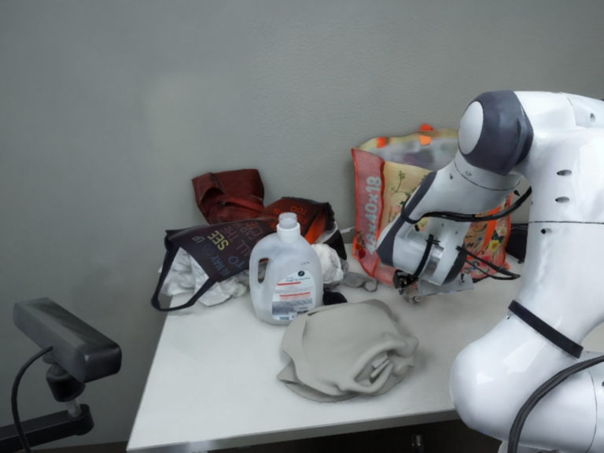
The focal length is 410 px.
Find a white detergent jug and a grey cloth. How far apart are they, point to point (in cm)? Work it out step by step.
White detergent jug: at (285, 254), depth ≈ 100.6 cm
Grey cloth: at (319, 347), depth ≈ 92.3 cm
Gap in the image plane ≈ 22.1 cm
Depth gap = 100.6 − 92.3 = 8.3 cm
Total distance = √(gap in the image plane² + depth gap²) = √(22.1² + 8.3²) = 23.6 cm
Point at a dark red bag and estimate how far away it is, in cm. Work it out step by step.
Position in the image: (244, 189)
Edge pixels: (195, 200), (264, 191)
Span in pixels = √((264 − 195)² + (200 − 191)²) = 70 px
Physical span ≈ 22.1 cm
Distance from the camera = focal length × physical span ÷ span in pixels = 410 × 22.1 ÷ 70 = 129.4 cm
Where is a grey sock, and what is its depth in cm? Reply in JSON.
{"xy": [356, 280], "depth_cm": 124.2}
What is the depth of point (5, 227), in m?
1.364
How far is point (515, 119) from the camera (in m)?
0.479
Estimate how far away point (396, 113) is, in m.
1.323
